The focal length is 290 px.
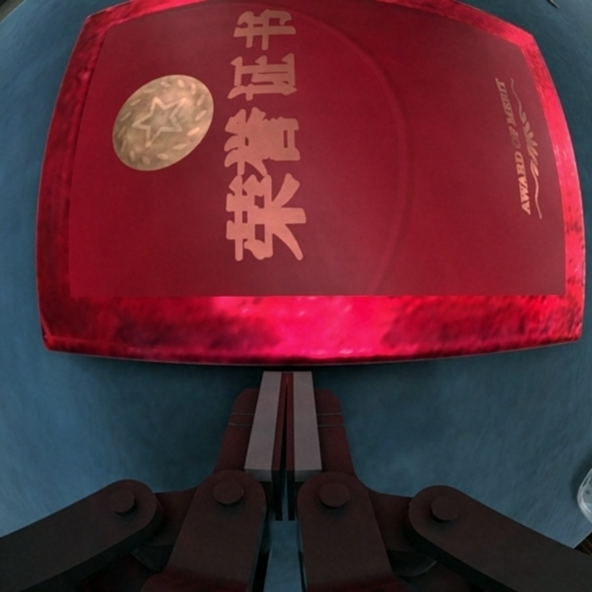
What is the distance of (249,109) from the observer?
71 mm

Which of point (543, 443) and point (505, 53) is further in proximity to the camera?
point (543, 443)

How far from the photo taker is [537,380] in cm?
9.2

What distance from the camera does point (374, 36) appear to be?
0.224 ft

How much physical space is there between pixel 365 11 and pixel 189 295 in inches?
4.61

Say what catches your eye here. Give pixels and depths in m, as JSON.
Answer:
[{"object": "certificate folder", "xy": [454, 215], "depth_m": 0.075}]

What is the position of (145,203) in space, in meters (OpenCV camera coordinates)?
(-0.044, -0.027, 0.074)

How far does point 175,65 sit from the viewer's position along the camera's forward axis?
6.9 cm

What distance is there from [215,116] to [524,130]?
0.356ft

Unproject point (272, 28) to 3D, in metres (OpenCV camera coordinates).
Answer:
(-0.008, -0.090, 0.068)

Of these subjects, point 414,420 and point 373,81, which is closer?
point 373,81

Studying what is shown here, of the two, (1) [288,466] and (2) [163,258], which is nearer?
(1) [288,466]

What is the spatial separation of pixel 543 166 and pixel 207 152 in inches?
4.64

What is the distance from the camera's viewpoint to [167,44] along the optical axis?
68 mm

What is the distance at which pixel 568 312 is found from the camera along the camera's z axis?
3.07 inches

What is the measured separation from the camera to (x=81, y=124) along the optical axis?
70 millimetres

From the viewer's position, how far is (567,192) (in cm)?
7.3

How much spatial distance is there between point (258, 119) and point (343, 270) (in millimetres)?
49
